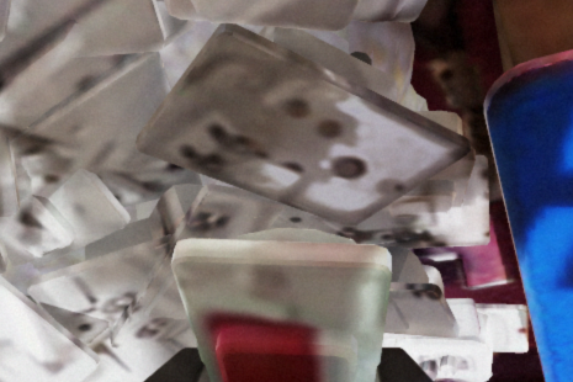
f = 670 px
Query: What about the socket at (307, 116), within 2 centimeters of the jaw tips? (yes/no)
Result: no
